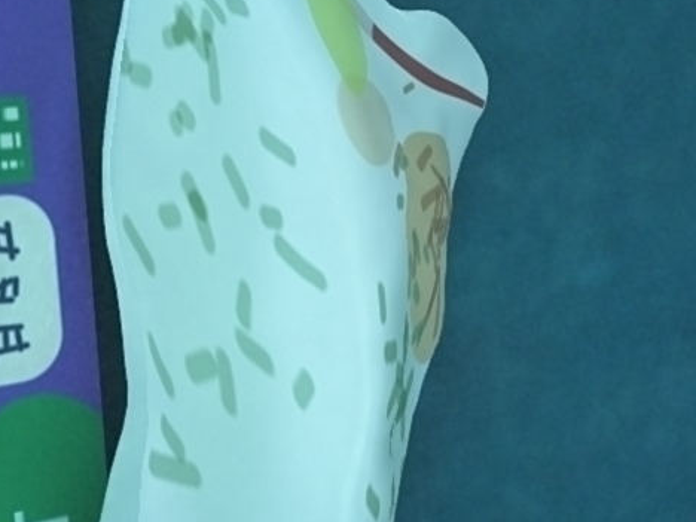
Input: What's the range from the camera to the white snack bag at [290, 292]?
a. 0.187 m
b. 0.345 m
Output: a
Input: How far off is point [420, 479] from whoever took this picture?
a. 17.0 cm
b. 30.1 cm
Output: b
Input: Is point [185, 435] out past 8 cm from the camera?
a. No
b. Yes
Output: b
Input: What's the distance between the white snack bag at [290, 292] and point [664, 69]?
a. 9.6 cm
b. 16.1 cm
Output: b
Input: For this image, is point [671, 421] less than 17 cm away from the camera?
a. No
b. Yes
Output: a
